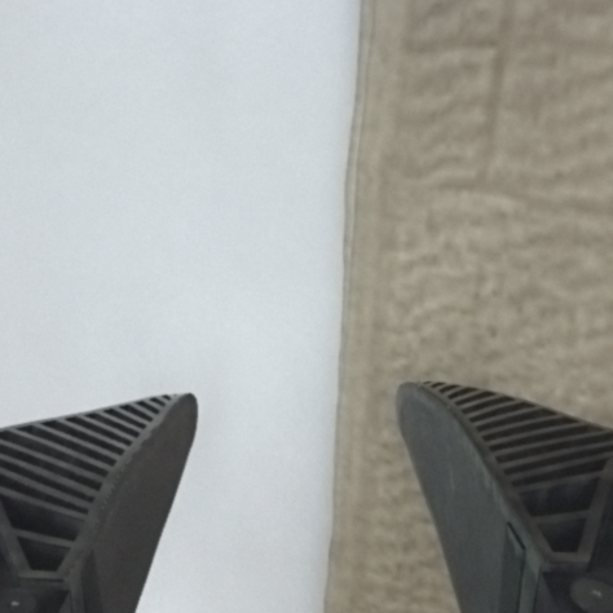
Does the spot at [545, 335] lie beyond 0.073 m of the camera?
yes
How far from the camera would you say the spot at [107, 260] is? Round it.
approximately 0.24 m
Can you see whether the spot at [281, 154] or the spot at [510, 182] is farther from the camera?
the spot at [281, 154]
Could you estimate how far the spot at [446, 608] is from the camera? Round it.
approximately 0.21 m
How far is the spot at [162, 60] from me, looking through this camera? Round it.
approximately 0.21 m
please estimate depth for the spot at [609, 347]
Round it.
approximately 0.17 m
